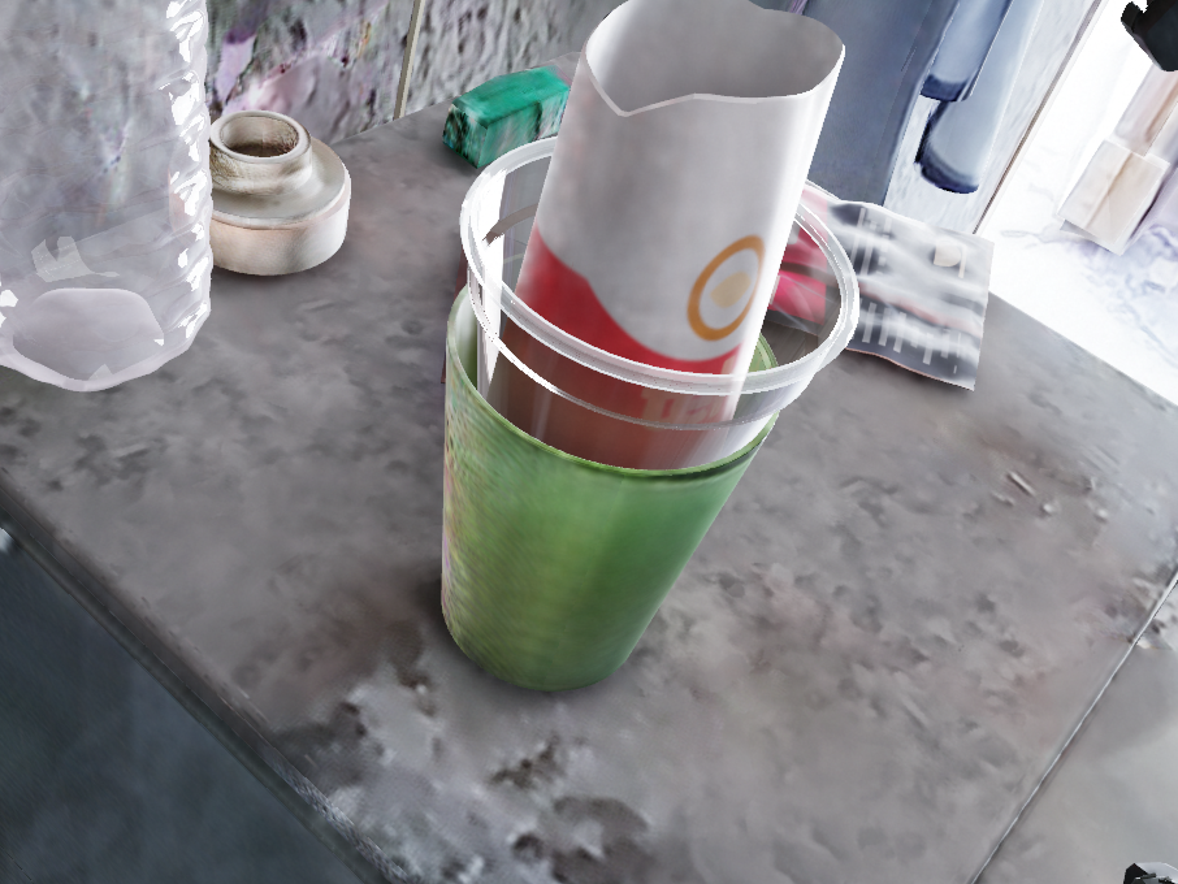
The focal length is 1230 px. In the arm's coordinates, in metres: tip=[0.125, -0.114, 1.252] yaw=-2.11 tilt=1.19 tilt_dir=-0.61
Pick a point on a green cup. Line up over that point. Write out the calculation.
Green cup: at (516, 563)
Where the gripper would land: below the picture
Offset right in the picture ≈ 0.018 m
Offset up in the picture ≈ 0.114 m
Picture right, in the arm's axes = (cos(yaw), sin(yaw)) = (cos(-2.11), sin(-2.11)) = (-0.513, -0.858)
Picture up, in the arm's axes = (-sin(yaw), cos(yaw)) = (0.858, -0.513)
Move = offset right * picture right + offset up * picture up = 0.018 * (-0.513, -0.858) + 0.114 * (0.858, -0.513) = (0.089, -0.074) m
New position = tip + move = (0.125, -0.114) + (0.089, -0.074) = (0.214, -0.188) m
Length of the move = sqrt(0.089^2 + (-0.074)^2) = 0.116 m
Already lined up (within 0.02 m)? 0.116 >= 0.02, so no
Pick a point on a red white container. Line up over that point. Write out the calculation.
Red white container: at (646, 239)
Where the gripper would land: below the picture
Offset right in the picture ≈ 0.028 m
Offset up in the picture ≈ 0.124 m
Picture right, in the arm's axes = (cos(yaw), sin(yaw)) = (cos(-2.11), sin(-2.11)) = (-0.513, -0.858)
Picture up, in the arm's axes = (-sin(yaw), cos(yaw)) = (0.858, -0.513)
Move = offset right * picture right + offset up * picture up = 0.028 * (-0.513, -0.858) + 0.124 * (0.858, -0.513) = (0.092, -0.088) m
New position = tip + move = (0.125, -0.114) + (0.092, -0.088) = (0.217, -0.202) m
Length of the move = sqrt(0.092^2 + (-0.088)^2) = 0.127 m
Already lined up (within 0.02 m)? 0.127 >= 0.02, so no
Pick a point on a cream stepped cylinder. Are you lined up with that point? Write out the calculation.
Cream stepped cylinder: at (268, 161)
Where the gripper would land: below the picture
Offset right in the picture ≈ -0.048 m
Offset up in the picture ≈ 0.266 m
Picture right, in the arm's axes = (cos(yaw), sin(yaw)) = (cos(-2.11), sin(-2.11)) = (-0.513, -0.858)
Picture up, in the arm's axes = (-sin(yaw), cos(yaw)) = (0.858, -0.513)
Move = offset right * picture right + offset up * picture up = -0.048 * (-0.513, -0.858) + 0.266 * (0.858, -0.513) = (0.253, -0.095) m
New position = tip + move = (0.125, -0.114) + (0.253, -0.095) = (0.378, -0.209) m
Length of the move = sqrt(0.253^2 + (-0.095)^2) = 0.270 m
Lined up (within 0.02 m)? 0.270 >= 0.02, so no
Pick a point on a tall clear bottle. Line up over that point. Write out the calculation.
Tall clear bottle: at (74, 74)
Where the gripper would land: below the picture
Offset right in the picture ≈ -0.079 m
Offset up in the picture ≈ 0.190 m
Picture right, in the arm's axes = (cos(yaw), sin(yaw)) = (cos(-2.11), sin(-2.11)) = (-0.513, -0.858)
Picture up, in the arm's axes = (-sin(yaw), cos(yaw)) = (0.858, -0.513)
Move = offset right * picture right + offset up * picture up = -0.079 * (-0.513, -0.858) + 0.190 * (0.858, -0.513) = (0.204, -0.030) m
New position = tip + move = (0.125, -0.114) + (0.204, -0.030) = (0.329, -0.144) m
Length of the move = sqrt(0.204^2 + (-0.030)^2) = 0.206 m
Already lined up (within 0.02 m)? 0.206 >= 0.02, so no
